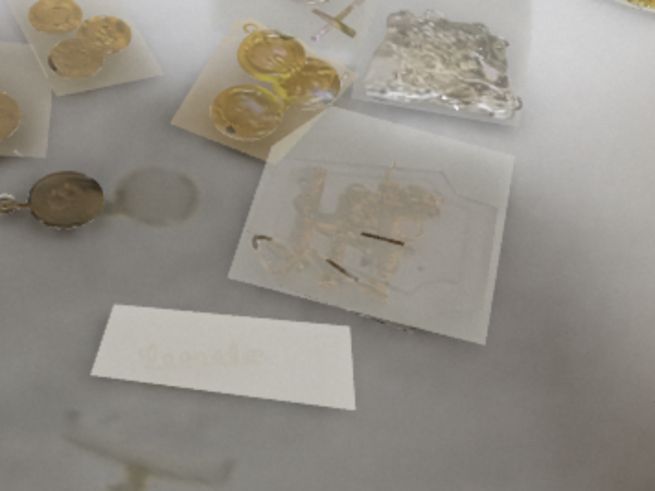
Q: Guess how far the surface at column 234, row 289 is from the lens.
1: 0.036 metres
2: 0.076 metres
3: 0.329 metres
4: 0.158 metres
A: 3
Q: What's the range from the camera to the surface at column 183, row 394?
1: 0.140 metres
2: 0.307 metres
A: 2
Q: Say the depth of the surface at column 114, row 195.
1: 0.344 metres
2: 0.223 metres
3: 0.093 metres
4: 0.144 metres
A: 1
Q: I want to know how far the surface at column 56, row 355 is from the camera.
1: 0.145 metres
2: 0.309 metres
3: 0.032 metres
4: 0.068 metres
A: 2
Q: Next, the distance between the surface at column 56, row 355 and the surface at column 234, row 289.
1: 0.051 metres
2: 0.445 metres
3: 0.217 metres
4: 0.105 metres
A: 1
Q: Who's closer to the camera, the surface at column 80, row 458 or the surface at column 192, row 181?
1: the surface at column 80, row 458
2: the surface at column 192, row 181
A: 1
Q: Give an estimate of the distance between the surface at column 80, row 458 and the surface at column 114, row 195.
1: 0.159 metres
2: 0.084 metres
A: 2
